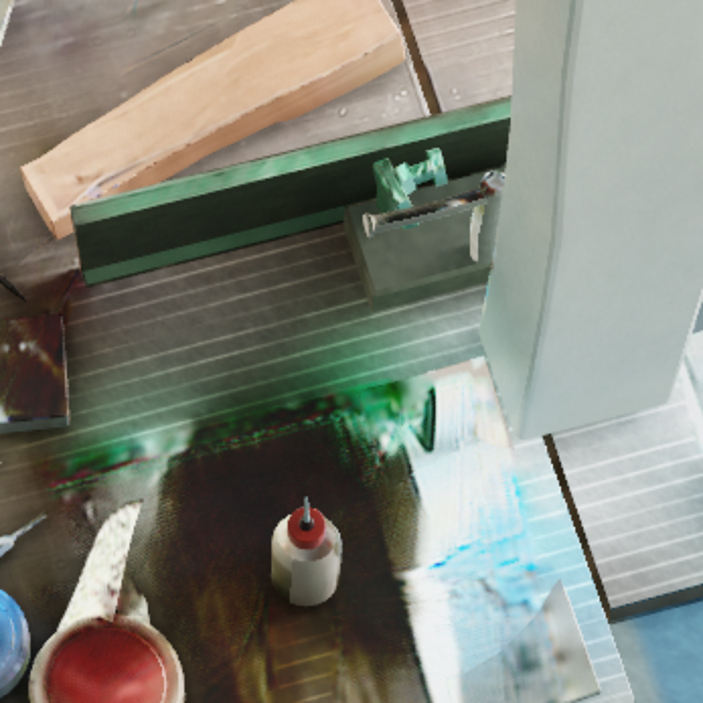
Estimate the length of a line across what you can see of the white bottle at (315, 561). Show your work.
Physical size ≈ 4.2 cm
Edges: (271, 560), (340, 563)
Size in the image = √((340 − 271)² + (563 − 560)²) = 69 px
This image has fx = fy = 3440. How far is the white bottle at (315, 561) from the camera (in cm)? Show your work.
Distance = focal length × physical size ÷ size in the image = 3440 × 4.2 ÷ 69 = 209.4 cm
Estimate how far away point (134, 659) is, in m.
2.118
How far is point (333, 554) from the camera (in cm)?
208.9
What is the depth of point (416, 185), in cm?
224.9
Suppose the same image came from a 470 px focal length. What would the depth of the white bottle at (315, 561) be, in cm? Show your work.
Distance = focal length × physical size ÷ size in the image = 470 × 4.2 ÷ 69 = 28.6 cm
